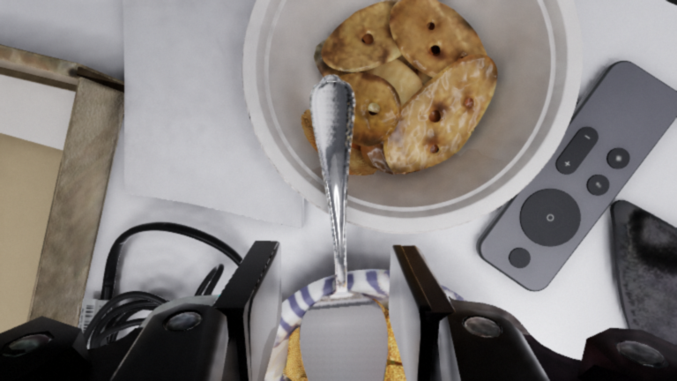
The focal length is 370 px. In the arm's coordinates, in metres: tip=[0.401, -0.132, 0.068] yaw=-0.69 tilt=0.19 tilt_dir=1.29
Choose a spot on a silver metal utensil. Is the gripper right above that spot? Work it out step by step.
Silver metal utensil: pixel (356, 331)
Going straight down, the gripper lands at: (353, 222)
Error right in the picture ~ 0.002 m
Error up in the picture ~ -0.056 m
Picture right, in the arm's axes = (cos(yaw), sin(yaw)) = (cos(-0.69), sin(-0.69)) = (0.771, -0.637)
Picture up, in the arm's axes = (-sin(yaw), cos(yaw)) = (0.637, 0.771)
Move = error right * picture right + error up * picture up = 0.002 * (0.771, -0.637) + (-0.056) * (0.637, 0.771) = (-0.034, -0.044) m
Target = tip + move = (0.401, -0.132) + (-0.034, -0.044) = (0.367, -0.176) m
Length of the move = sqrt((-0.034)**2 + (-0.044)**2) = 0.056 m
Lined up (within 0.02 m)? 0.056 >= 0.02, so no
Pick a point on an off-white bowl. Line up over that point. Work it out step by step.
Off-white bowl: pixel (405, 204)
Going straight down, the gripper lands at: (353, 222)
Error right in the picture ~ 0.027 m
Error up in the picture ~ 0.014 m
Picture right, in the arm's axes = (cos(yaw), sin(yaw)) = (cos(-0.69), sin(-0.69)) = (0.771, -0.637)
Picture up, in the arm's axes = (-sin(yaw), cos(yaw)) = (0.637, 0.771)
Move = error right * picture right + error up * picture up = 0.027 * (0.771, -0.637) + 0.014 * (0.637, 0.771) = (0.030, -0.006) m
Target = tip + move = (0.401, -0.132) + (0.030, -0.006) = (0.431, -0.138) m
Length of the move = sqrt(0.030**2 + (-0.006)**2) = 0.031 m
Lined up before moving (within 0.02 m)? 0.031 >= 0.02, so no
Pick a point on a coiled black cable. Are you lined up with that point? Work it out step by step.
Coiled black cable: pixel (152, 304)
Going straight down, the gripper lands at: (353, 222)
Error right in the picture ~ -0.116 m
Error up in the picture ~ -0.045 m
Picture right, in the arm's axes = (cos(yaw), sin(yaw)) = (cos(-0.69), sin(-0.69)) = (0.771, -0.637)
Picture up, in the arm's axes = (-sin(yaw), cos(yaw)) = (0.637, 0.771)
Move = error right * picture right + error up * picture up = -0.116 * (0.771, -0.637) + (-0.045) * (0.637, 0.771) = (-0.118, 0.039) m
Target = tip + move = (0.401, -0.132) + (-0.118, 0.039) = (0.283, -0.093) m
Length of the move = sqrt((-0.118)**2 + 0.039**2) = 0.124 m
Lined up (within 0.02 m)? 0.124 >= 0.02, so no
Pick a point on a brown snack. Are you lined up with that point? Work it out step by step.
Brown snack: pixel (458, 122)
Going straight down, the gripper lands at: (353, 222)
Error right in the picture ~ 0.060 m
Error up in the picture ~ 0.058 m
Picture right, in the arm's axes = (cos(yaw), sin(yaw)) = (cos(-0.69), sin(-0.69)) = (0.771, -0.637)
Picture up, in the arm's axes = (-sin(yaw), cos(yaw)) = (0.637, 0.771)
Move = error right * picture right + error up * picture up = 0.060 * (0.771, -0.637) + 0.058 * (0.637, 0.771) = (0.083, 0.006) m
Target = tip + move = (0.401, -0.132) + (0.083, 0.006) = (0.484, -0.126) m
Length of the move = sqrt(0.083**2 + 0.006**2) = 0.083 m
Lined up (within 0.02 m)? 0.083 >= 0.02, so no
